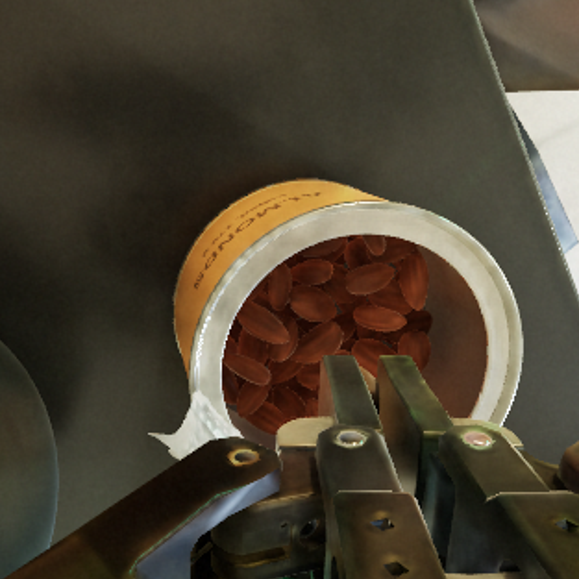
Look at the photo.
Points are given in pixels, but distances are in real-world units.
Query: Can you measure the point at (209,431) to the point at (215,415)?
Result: 0.6 cm
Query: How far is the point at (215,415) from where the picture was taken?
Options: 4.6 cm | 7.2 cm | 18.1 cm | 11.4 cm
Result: 18.1 cm
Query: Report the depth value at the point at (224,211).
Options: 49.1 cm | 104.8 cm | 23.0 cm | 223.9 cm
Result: 23.0 cm
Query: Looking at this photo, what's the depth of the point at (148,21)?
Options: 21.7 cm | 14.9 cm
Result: 21.7 cm
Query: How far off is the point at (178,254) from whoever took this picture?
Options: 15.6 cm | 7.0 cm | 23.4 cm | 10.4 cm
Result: 23.4 cm
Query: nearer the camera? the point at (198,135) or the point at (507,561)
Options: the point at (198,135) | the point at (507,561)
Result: the point at (507,561)
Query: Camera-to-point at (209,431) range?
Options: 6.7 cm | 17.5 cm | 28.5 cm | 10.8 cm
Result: 17.5 cm
